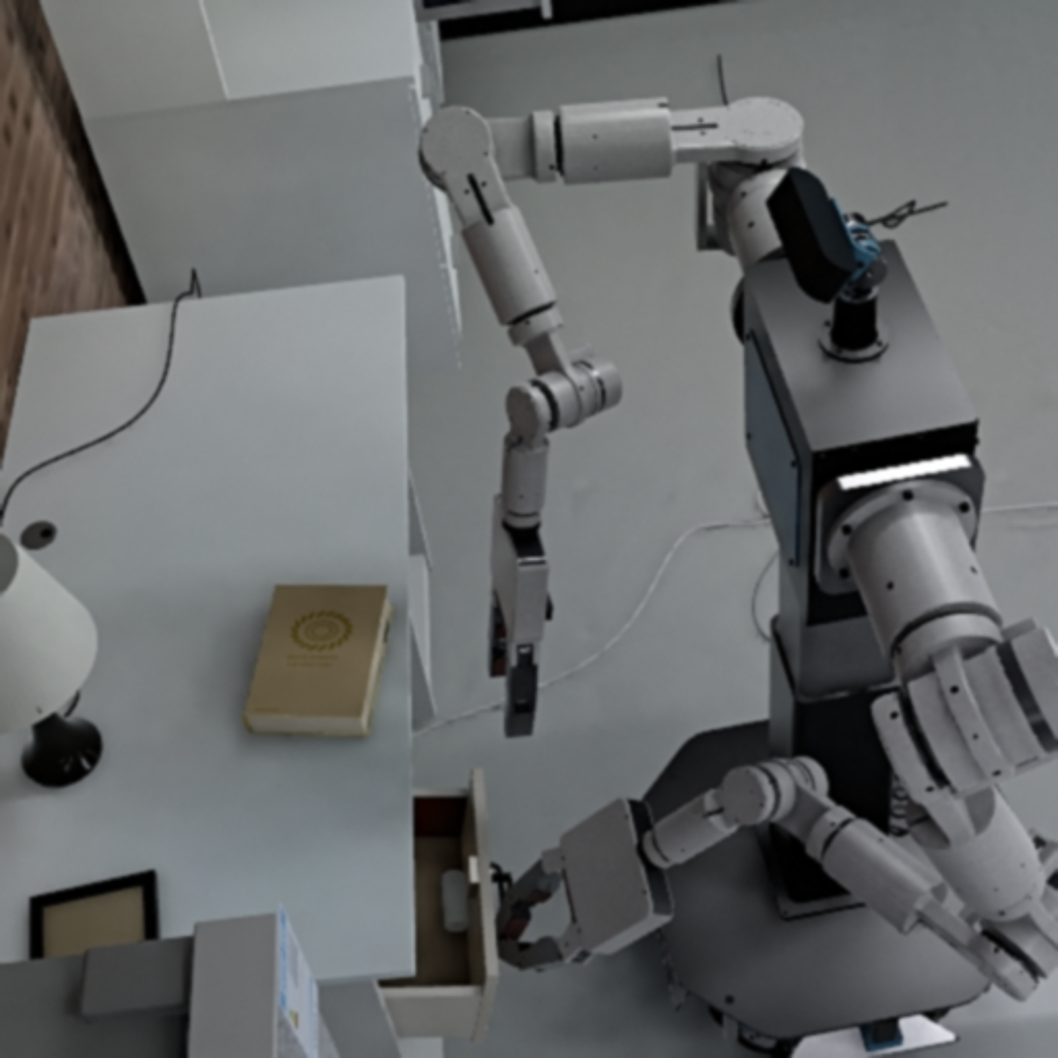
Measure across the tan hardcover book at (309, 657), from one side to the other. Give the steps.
True size ≈ 16.0 cm
Edge pixels: (260, 648), (380, 670)
Apparent size = √((380 - 260)² + (670 - 648)²) = 122 px
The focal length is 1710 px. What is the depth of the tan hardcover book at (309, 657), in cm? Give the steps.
Depth = focal length × true size / apparent size = 1710 × 16.0 / 122 = 224.3 cm
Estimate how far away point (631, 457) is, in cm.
346.0
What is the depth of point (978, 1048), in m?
2.594
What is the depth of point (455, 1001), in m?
2.142
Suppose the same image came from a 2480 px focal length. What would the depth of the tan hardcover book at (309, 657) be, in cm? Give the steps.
Depth = focal length × true size / apparent size = 2480 × 16.0 / 122 = 325.2 cm
